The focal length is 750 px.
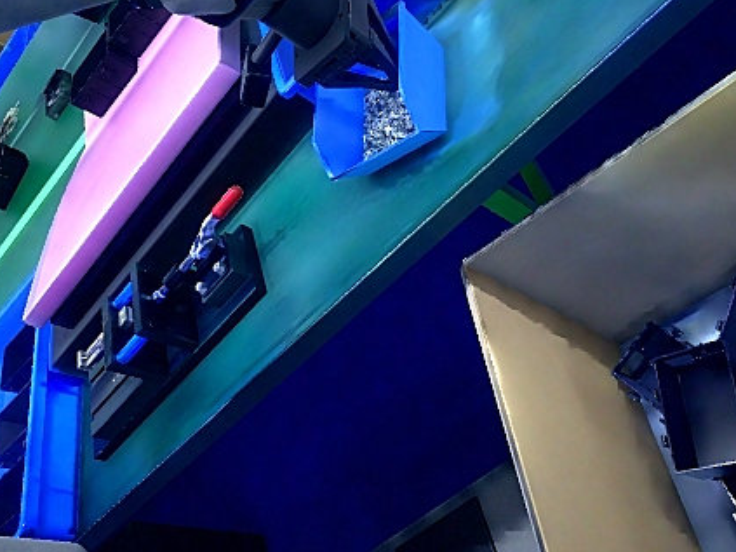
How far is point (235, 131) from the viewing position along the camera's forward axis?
33.81 inches

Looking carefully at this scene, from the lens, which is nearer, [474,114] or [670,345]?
[474,114]

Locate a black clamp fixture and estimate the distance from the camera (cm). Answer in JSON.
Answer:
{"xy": [127, 364], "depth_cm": 85.2}

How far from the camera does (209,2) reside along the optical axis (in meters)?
0.54

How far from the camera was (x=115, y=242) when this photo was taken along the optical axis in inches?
36.71

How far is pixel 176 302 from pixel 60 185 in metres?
0.72

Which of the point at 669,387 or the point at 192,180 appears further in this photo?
the point at 192,180

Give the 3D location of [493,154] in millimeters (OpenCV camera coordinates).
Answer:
(107, -104, 636)

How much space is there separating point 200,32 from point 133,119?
0.546 ft

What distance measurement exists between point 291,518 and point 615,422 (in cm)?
119.6

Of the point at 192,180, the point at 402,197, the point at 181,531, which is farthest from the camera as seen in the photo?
the point at 181,531

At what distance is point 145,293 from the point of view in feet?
2.79

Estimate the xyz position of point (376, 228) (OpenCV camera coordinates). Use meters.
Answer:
(0.009, -0.045, 0.718)

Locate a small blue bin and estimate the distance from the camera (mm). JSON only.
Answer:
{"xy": [425, 96], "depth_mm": 675}

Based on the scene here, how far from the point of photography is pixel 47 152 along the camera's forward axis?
1.59 m

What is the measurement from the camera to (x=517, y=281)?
2.614 ft

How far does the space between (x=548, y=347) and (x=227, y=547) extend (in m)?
1.26

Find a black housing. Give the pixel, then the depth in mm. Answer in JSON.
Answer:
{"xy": [719, 424], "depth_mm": 772}

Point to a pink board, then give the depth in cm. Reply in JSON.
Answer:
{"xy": [204, 77], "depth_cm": 80.6}

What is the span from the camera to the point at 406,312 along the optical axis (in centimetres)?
176.9

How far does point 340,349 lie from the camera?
1903 mm
